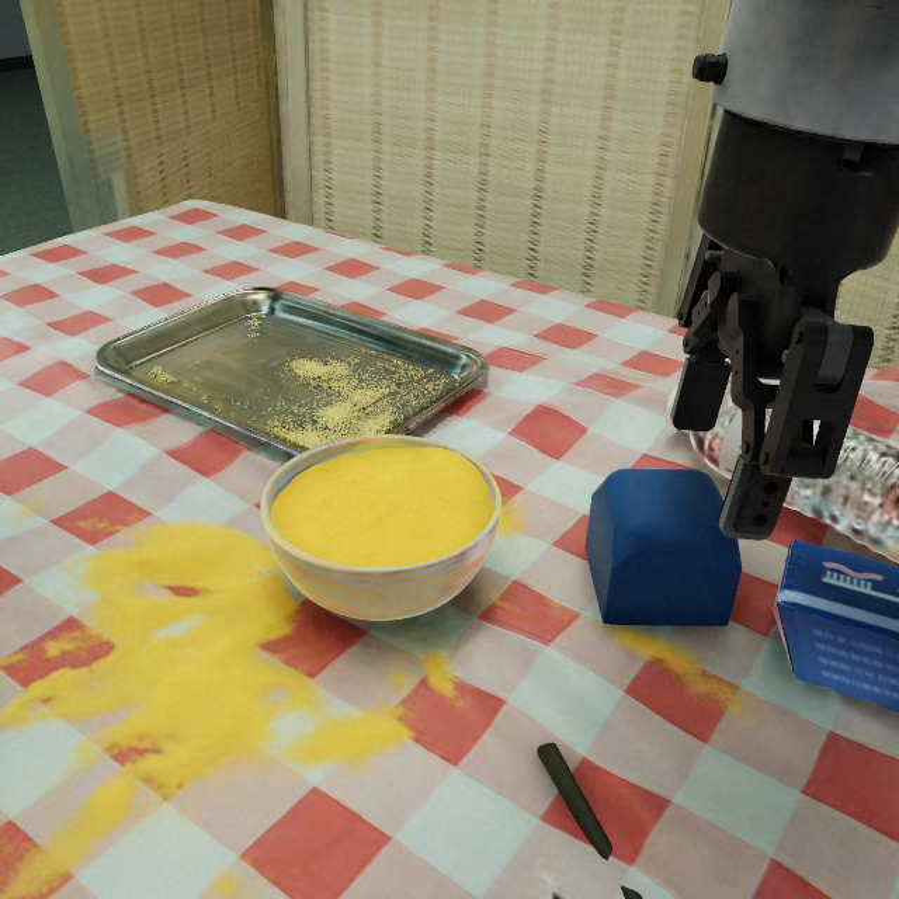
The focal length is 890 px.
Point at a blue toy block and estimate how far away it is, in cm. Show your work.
Position in the image: (666, 538)
Edges: (663, 468), (663, 625)
Span in the image = 625 - 468 = 157 px
True span ≈ 7.7 cm
Distance from the camera = focal length · true span / span in the image = 890 · 7.7 / 157 = 43.6 cm
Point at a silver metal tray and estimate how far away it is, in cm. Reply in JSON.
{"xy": [388, 398], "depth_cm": 61.9}
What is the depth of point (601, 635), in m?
0.422
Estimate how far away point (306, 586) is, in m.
0.398
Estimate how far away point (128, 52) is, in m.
1.131
